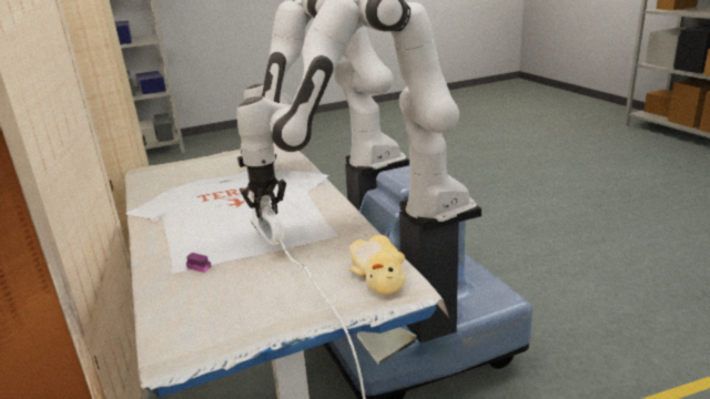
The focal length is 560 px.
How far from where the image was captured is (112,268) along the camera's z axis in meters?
1.92

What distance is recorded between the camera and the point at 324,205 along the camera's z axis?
1911mm

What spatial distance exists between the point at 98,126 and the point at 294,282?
50.83 inches

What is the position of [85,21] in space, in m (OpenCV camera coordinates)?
(-1.021, -0.676, 2.131)

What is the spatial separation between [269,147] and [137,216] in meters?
0.67

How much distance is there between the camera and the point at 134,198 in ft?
6.76

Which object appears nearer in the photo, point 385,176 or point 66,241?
point 66,241

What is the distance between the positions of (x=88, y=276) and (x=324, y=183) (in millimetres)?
848

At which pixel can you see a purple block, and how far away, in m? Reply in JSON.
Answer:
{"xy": [199, 265], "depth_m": 1.550}

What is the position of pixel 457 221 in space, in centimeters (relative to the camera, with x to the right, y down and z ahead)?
(31.9, 6.7, 174.4)

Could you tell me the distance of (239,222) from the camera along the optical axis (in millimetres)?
1826

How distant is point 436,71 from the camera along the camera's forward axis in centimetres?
155.8

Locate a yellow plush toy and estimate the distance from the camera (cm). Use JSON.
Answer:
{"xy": [369, 264], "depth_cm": 143.2}

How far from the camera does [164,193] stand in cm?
208.6

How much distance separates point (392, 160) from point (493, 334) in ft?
2.46

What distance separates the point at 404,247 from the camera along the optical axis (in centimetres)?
186.0

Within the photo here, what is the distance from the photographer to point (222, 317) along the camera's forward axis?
1.36 metres

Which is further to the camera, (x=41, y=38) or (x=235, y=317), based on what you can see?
(x=41, y=38)

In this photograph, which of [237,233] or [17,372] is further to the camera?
[237,233]
